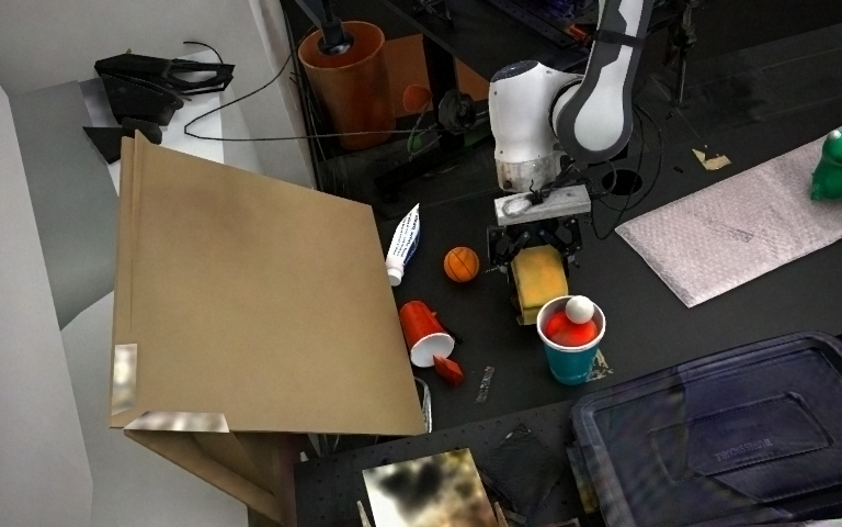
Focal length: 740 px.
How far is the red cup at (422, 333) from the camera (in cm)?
118.8
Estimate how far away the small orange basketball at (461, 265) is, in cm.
124.7
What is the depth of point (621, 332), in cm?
117.8
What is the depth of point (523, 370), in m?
1.157
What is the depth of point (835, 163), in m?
1.226
